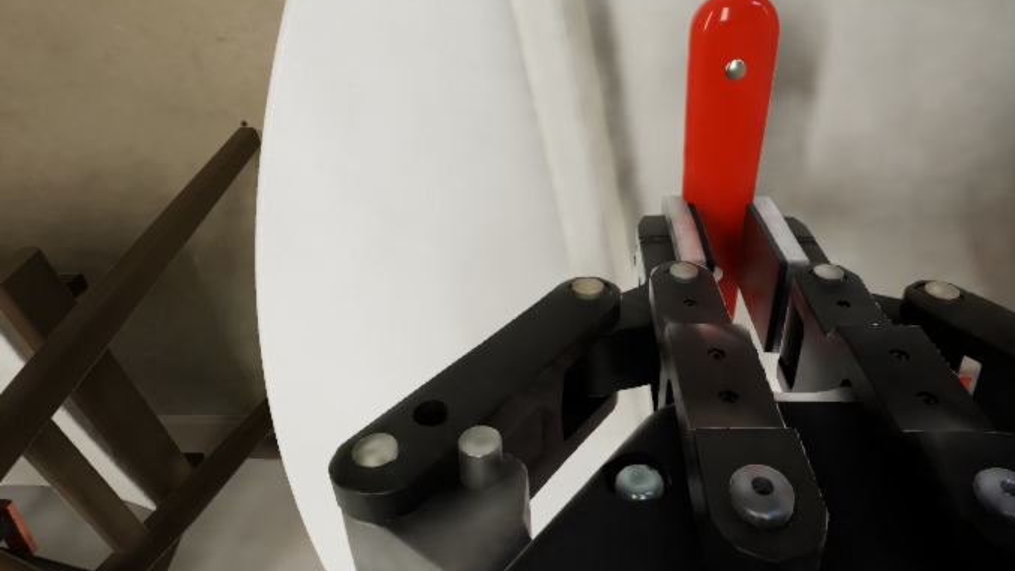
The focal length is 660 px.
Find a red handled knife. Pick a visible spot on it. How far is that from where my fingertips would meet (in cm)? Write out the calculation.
Where the fingertips would meet: pixel (711, 233), depth ≈ 16.7 cm
Red handled knife: pixel (717, 95), depth ≈ 14.3 cm
Forward = object depth - fingertip depth = 14.3 - 16.7 = -2.4 cm
Right of the fingertips ≈ -0.4 cm
Down from the fingertips ≈ -3.0 cm
Straight-line distance = √(forward² + right² + down²) = √((-2.4)² + (-0.4)² + (-3.0)²) = 3.9 cm
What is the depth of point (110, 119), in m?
0.997
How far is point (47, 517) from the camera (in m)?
1.113
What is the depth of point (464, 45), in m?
0.190
